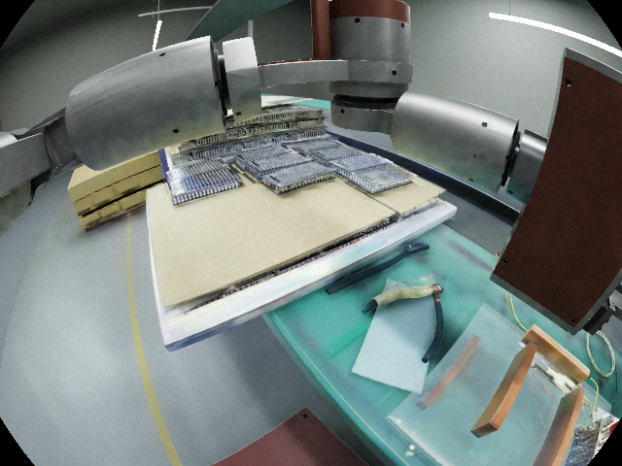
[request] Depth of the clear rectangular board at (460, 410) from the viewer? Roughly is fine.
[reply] It's 15 cm away.
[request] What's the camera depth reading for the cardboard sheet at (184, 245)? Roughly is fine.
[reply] I'd say 32 cm.
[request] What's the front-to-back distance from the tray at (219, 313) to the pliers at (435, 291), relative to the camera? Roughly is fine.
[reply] About 4 cm.
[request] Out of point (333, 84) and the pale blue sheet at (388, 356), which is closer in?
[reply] That's point (333, 84).
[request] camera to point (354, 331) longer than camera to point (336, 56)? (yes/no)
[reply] yes
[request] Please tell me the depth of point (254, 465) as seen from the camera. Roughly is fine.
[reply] Approximately 39 cm.
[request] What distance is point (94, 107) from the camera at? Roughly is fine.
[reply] 10 cm.
